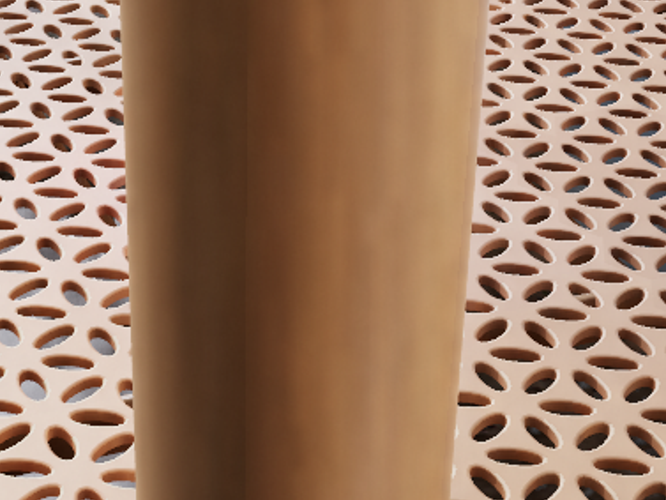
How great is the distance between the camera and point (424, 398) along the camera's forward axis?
18.1 centimetres

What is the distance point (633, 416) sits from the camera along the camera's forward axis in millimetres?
438

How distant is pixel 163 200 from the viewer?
6.57 inches

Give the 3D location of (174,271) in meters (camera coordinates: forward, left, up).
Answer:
(0.170, 0.017, -0.002)

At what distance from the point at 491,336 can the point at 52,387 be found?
130 mm

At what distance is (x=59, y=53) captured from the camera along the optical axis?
0.624 m

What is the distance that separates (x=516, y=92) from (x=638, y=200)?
8.7 centimetres

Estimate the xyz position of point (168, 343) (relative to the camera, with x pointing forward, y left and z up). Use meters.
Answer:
(0.176, 0.018, -0.010)

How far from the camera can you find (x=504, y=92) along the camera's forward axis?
61.6 centimetres

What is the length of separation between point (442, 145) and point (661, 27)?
532mm

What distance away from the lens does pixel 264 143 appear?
157mm

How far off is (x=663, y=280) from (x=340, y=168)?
0.356m

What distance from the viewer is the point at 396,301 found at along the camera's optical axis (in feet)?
0.558

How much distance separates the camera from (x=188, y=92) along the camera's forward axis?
15.8 centimetres

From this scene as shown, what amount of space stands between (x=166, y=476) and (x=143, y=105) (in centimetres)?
4.7

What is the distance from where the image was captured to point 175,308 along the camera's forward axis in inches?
6.80

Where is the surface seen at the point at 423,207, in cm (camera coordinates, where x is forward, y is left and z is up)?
(16.6, -0.9, 0.4)
